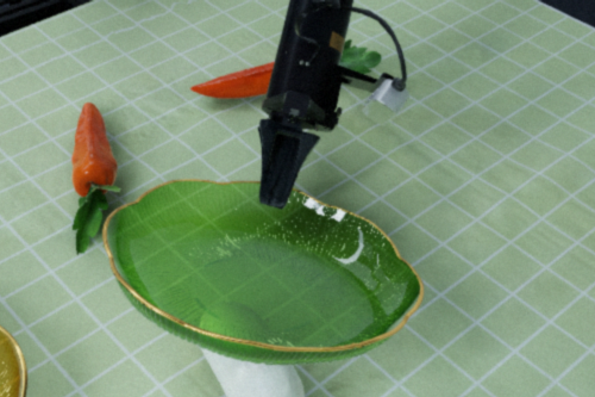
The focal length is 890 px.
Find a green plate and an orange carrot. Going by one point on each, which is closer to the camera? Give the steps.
Green plate: at (286, 293), depth ≈ 70.9 cm
Orange carrot: at (92, 155), depth ≈ 81.8 cm
Compare the depths: 70.9 < 81.8
Closer to the camera: green plate
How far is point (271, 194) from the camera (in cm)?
79.0
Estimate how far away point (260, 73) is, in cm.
94.0
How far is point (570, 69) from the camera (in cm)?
101.1
